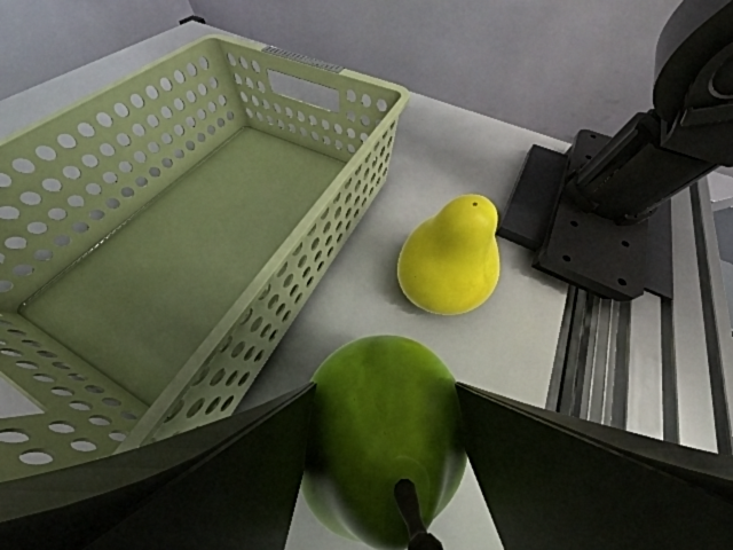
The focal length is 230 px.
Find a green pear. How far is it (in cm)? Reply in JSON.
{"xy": [371, 440], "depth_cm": 5.3}
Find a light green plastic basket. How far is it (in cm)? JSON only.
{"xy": [151, 267], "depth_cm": 19.8}
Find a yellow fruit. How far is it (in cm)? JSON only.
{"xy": [459, 238], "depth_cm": 13.0}
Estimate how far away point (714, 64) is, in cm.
11.6
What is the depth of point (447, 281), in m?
0.15
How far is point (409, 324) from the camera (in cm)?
18.6
